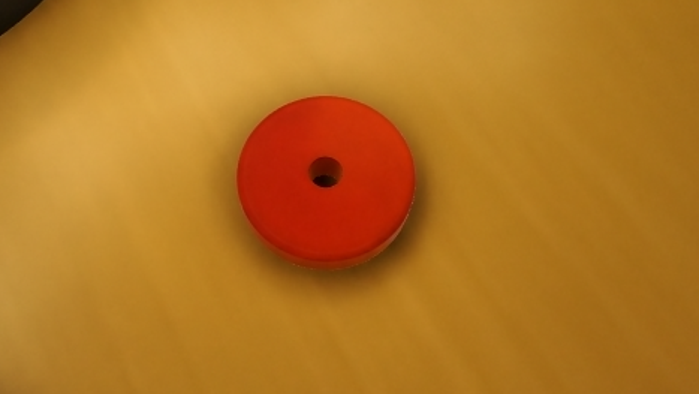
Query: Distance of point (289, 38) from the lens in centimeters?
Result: 16.9
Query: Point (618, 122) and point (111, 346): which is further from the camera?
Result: point (618, 122)
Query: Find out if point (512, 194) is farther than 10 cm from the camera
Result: Yes
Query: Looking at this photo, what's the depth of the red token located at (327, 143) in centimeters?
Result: 14.7
